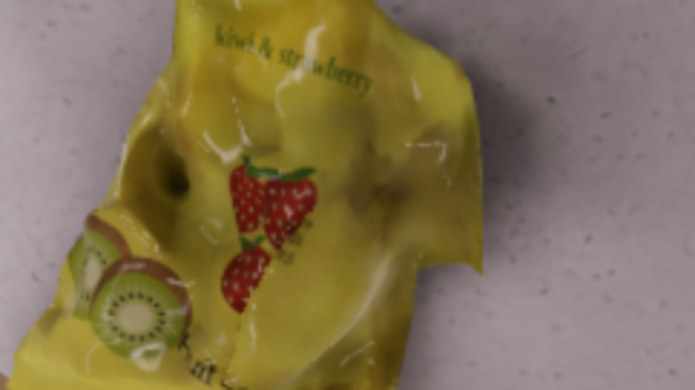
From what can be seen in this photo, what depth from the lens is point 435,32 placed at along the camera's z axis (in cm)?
20.6

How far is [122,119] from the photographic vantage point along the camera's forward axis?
201mm

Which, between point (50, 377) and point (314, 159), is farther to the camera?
point (50, 377)

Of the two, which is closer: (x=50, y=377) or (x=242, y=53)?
(x=242, y=53)

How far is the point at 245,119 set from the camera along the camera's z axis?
0.16 metres

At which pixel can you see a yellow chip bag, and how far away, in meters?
(323, 121), 0.154 meters

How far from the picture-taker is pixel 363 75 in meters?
0.16

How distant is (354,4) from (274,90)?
2.7cm

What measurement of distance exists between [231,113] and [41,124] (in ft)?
0.25

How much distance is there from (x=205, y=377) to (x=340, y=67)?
8.3 centimetres

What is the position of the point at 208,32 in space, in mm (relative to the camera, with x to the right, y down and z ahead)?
(-33, -38, 153)

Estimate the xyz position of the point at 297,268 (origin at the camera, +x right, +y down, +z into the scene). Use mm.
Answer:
(-12, 17, 156)

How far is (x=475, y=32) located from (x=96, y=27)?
0.377 feet

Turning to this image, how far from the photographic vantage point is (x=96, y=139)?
0.661ft

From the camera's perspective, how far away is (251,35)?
155 millimetres

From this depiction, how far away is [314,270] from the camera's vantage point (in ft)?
0.52

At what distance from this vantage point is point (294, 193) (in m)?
0.15
